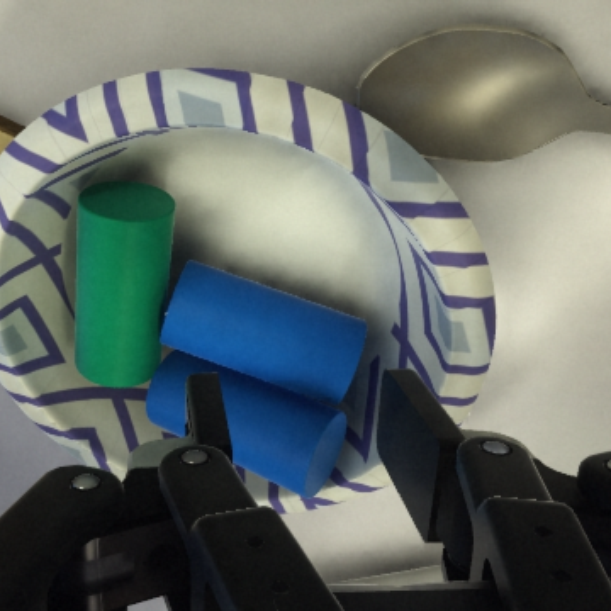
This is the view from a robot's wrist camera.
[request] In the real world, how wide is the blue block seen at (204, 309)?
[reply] 0.027 metres
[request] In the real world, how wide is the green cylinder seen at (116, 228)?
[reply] 0.027 metres
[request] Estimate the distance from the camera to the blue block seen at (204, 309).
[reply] 0.218 metres
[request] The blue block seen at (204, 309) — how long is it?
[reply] 0.058 metres
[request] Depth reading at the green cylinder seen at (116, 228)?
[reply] 0.202 metres
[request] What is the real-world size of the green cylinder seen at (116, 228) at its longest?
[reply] 0.063 metres
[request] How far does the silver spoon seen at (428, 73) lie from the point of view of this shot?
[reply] 0.188 metres
